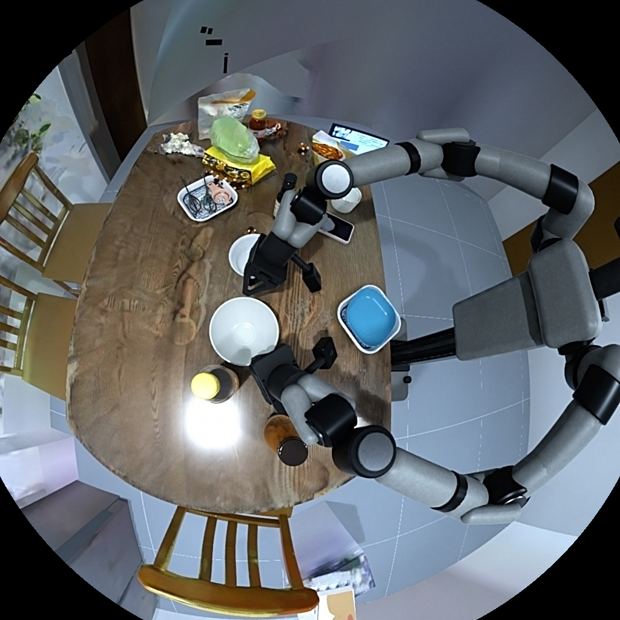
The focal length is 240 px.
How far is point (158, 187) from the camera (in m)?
0.58
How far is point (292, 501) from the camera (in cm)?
44.8
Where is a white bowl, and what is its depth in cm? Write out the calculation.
Location: (249, 326)
Opposite edges: (213, 348), (272, 311)
Size in pixels = √((272 - 213)² + (348 - 311)²) = 70 px
Real size ≈ 14.4 cm
Depth = focal length × real size / size in pixels = 240 × 14.4 / 70 = 49.4 cm
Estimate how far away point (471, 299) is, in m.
0.55
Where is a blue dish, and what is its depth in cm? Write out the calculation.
Location: (366, 310)
Opposite edges: (352, 299), (388, 335)
Size in pixels = √((388 - 352)² + (335 - 299)²) = 51 px
Real size ≈ 13.0 cm
Depth = focal length × real size / size in pixels = 240 × 13.0 / 51 = 61.2 cm
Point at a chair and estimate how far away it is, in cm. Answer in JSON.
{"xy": [289, 562], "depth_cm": 41.5}
